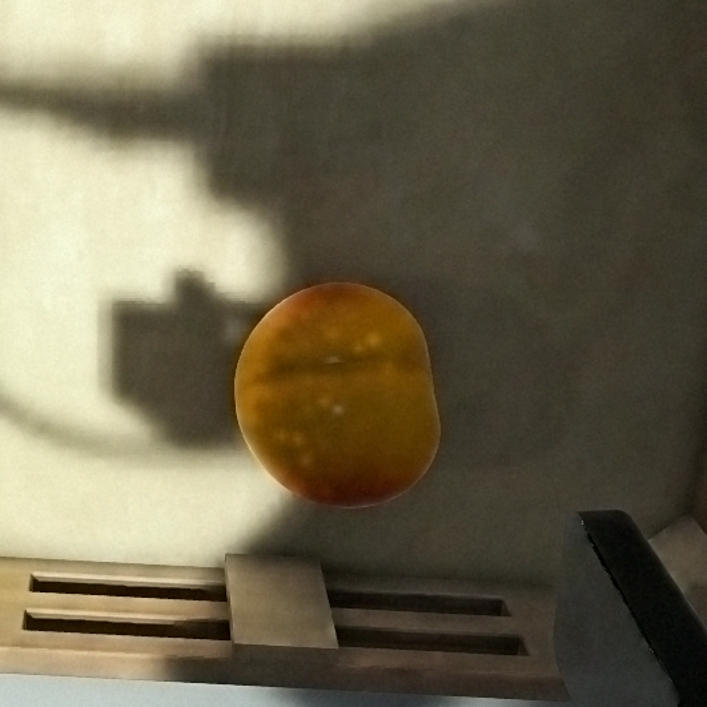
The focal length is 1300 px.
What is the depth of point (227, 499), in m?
0.405
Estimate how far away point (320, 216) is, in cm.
37.8
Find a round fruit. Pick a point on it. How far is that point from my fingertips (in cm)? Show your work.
Where the fingertips would meet: pixel (201, 516), depth ~ 17.0 cm
Round fruit: pixel (350, 369), depth ~ 33.4 cm
Forward = object depth - fingertip depth = 33.4 - 17.0 = 16.4 cm
Right of the fingertips ~ 4.3 cm
Down from the fingertips ~ -0.4 cm
Straight-line distance = sqrt(forward**2 + right**2 + down**2) = sqrt(16.4**2 + 4.3**2 + (-0.4)**2) = 17.0 cm
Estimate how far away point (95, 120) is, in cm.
36.9
